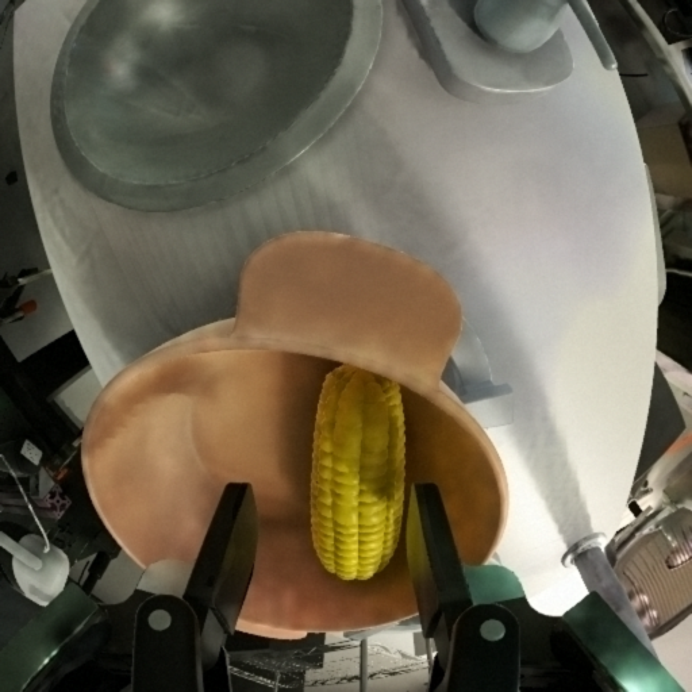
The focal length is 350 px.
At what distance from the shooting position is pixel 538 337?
0.462 feet

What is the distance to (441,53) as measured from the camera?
0.294 feet

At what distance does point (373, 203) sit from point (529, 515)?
20.4 centimetres

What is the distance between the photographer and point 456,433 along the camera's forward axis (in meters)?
0.095

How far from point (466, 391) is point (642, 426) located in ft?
0.479

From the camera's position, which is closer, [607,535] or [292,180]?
[292,180]

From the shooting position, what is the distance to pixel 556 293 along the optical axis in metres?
0.133

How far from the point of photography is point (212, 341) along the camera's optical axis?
58 mm

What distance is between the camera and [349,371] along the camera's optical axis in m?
0.093

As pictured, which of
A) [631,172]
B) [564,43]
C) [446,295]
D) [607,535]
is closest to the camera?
[446,295]

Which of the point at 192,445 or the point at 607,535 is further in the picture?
the point at 607,535

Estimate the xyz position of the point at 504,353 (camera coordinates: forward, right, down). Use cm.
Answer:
(14.4, 7.1, 0.3)

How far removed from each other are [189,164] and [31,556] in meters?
0.560

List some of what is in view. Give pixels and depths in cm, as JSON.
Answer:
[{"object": "corn cob", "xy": [346, 462], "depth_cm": 8.9}, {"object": "tap knob", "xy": [530, 34], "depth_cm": 6.8}]

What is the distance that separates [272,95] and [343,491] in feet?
0.607

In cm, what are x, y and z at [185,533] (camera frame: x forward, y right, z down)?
(11.2, -6.2, 7.3)

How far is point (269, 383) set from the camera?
0.364ft

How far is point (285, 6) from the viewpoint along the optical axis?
4.67 inches
